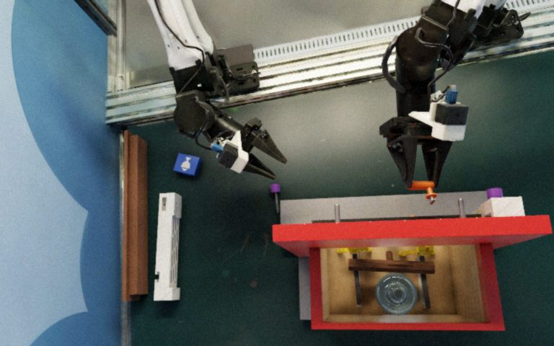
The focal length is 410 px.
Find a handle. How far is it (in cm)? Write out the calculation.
Position in the image: (428, 185)
Endpoints: (414, 180), (436, 196)
Span in the image = sqrt((436 - 414)**2 + (196 - 180)**2) = 27 px
True span ~ 3.8 cm
Distance from the camera = focal length * true span / span in the image = 410 * 3.8 / 27 = 57.7 cm
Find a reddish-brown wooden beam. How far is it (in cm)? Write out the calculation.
Position in the image: (136, 236)
Endpoints: (134, 300), (136, 135)
Span in the image = sqrt((136 - 134)**2 + (300 - 135)**2) = 165 px
True span ~ 38.3 cm
Distance from the camera = focal length * true span / span in the image = 410 * 38.3 / 165 = 95.2 cm
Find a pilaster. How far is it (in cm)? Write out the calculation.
Position in the image: (169, 287)
Endpoints: (166, 300), (172, 192)
Span in the image = sqrt((172 - 166)**2 + (300 - 192)**2) = 108 px
True span ~ 23.8 cm
Distance from the camera = focal length * true span / span in the image = 410 * 23.8 / 108 = 90.4 cm
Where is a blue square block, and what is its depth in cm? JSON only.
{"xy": [185, 166], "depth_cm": 97.8}
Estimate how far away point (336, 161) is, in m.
0.94
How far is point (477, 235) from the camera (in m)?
0.54
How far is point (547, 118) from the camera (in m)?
0.88
